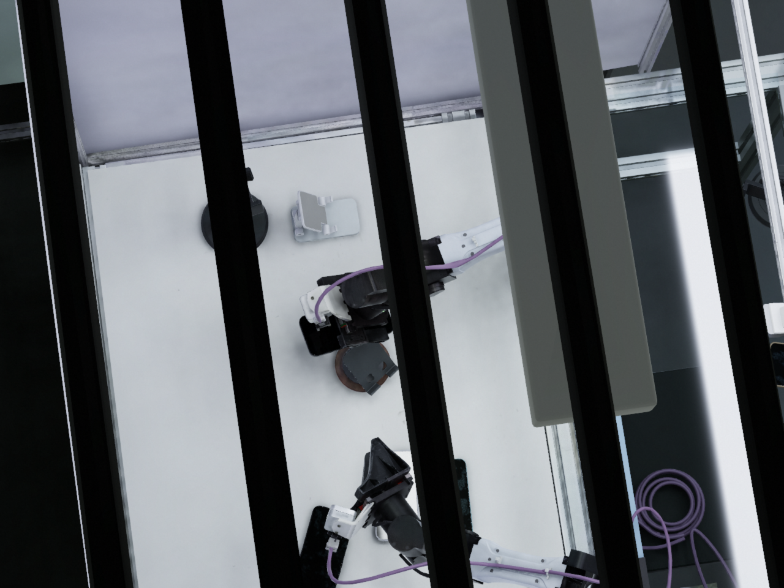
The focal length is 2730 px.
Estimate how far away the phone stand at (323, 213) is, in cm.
468.6
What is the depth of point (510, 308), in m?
4.67
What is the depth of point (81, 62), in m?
4.20
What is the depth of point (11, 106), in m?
5.66
